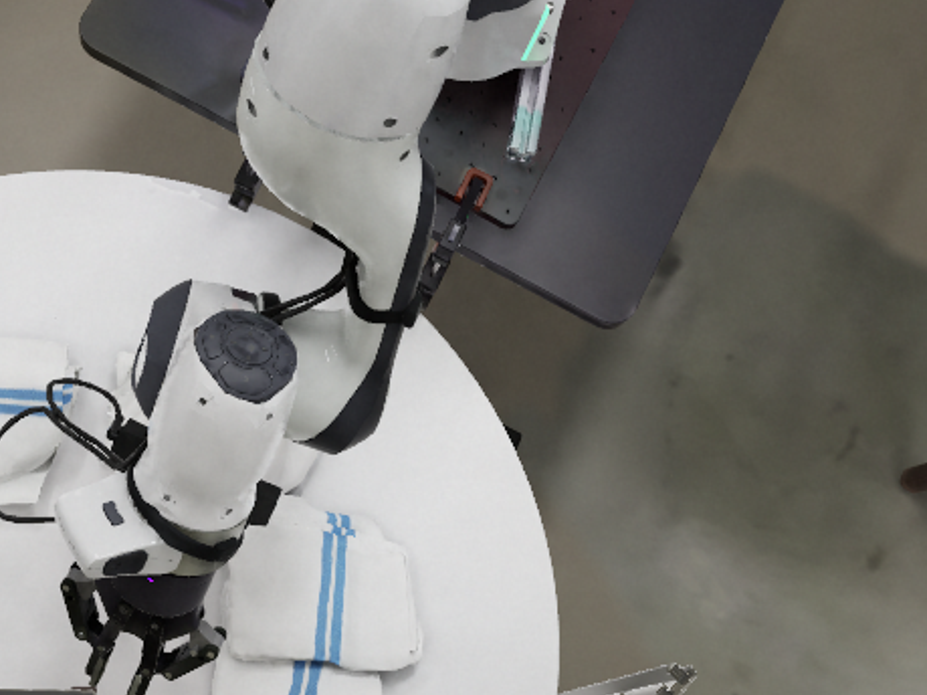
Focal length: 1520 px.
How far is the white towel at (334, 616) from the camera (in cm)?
143.9
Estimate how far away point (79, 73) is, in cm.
235.6
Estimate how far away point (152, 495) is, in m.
1.02
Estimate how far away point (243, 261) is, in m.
1.53
